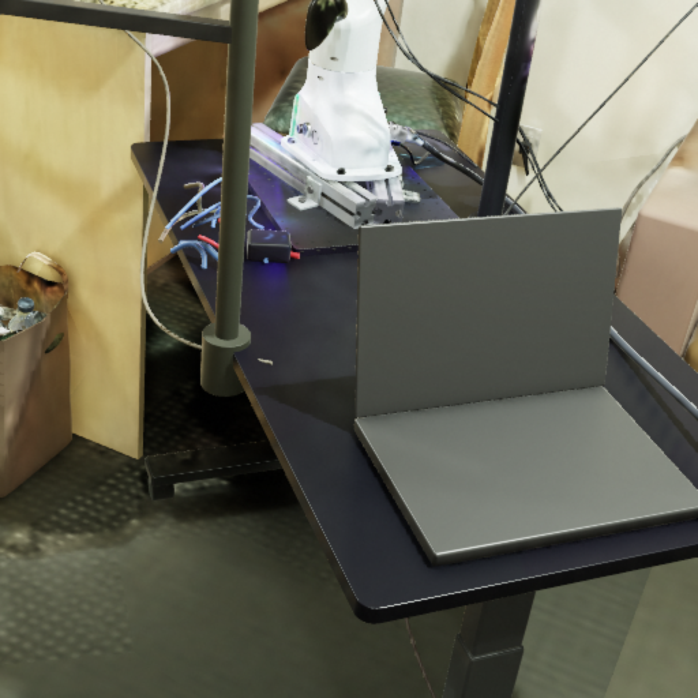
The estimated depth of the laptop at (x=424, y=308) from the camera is 4.3 feet.
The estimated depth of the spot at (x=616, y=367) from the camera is 5.0 feet.
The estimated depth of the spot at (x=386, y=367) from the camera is 4.3 feet.
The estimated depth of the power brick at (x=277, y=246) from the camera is 5.4 feet.
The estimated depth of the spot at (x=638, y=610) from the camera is 7.2 feet.
